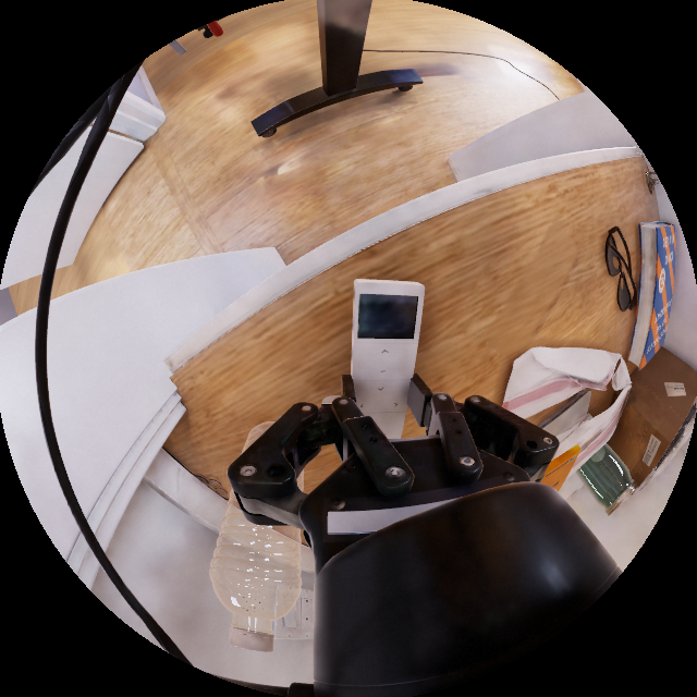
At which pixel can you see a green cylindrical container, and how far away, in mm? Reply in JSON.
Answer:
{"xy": [591, 479], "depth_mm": 254}

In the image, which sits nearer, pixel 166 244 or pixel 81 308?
pixel 81 308

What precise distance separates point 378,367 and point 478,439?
0.076m

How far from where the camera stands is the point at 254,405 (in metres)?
0.210

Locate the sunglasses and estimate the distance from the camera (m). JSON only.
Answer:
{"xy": [619, 295], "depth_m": 0.174}

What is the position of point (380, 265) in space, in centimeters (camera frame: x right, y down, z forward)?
(2.3, -5.9, 16.4)

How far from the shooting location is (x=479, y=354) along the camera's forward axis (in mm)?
200

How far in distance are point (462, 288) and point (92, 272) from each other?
1611mm

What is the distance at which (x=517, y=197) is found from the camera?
0.461ft

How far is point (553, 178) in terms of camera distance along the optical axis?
0.128 meters

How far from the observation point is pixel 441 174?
71.9 centimetres

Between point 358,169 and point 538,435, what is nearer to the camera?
point 538,435

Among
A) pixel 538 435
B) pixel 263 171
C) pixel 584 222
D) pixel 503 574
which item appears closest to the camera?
pixel 503 574

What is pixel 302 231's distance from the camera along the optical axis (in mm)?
800

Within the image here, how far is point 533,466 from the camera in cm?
7.4

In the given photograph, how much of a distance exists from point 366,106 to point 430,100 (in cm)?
27.2

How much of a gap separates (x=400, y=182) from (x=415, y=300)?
845 millimetres

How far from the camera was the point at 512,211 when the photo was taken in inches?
5.75

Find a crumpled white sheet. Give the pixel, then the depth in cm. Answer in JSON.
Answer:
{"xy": [535, 382], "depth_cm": 20.6}

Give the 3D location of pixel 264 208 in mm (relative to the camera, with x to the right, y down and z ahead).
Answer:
(-307, -509, 751)
